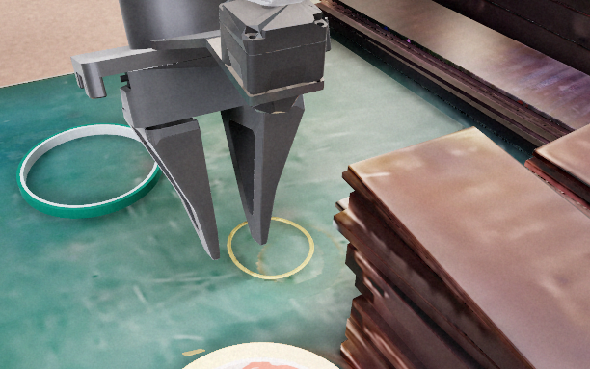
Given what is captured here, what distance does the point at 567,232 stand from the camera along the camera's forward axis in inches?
8.13

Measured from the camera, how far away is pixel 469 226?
20.7 centimetres

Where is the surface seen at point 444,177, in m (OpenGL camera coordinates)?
(0.057, 0.003, -0.228)

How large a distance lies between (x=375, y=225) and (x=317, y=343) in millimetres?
78

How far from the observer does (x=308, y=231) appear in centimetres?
32.5

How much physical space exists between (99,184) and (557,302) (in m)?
0.260

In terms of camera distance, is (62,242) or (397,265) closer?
(397,265)

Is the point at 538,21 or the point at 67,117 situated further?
the point at 538,21

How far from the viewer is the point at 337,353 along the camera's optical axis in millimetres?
267

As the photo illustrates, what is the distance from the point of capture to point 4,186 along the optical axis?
347 millimetres

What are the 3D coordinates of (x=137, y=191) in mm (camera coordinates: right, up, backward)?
(-89, -4, -337)

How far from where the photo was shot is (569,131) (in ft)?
1.174

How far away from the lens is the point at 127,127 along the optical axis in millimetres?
383

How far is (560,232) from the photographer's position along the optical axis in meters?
0.207

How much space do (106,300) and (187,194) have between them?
7.7cm

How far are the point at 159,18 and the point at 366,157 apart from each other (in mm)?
183

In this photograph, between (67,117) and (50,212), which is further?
(67,117)
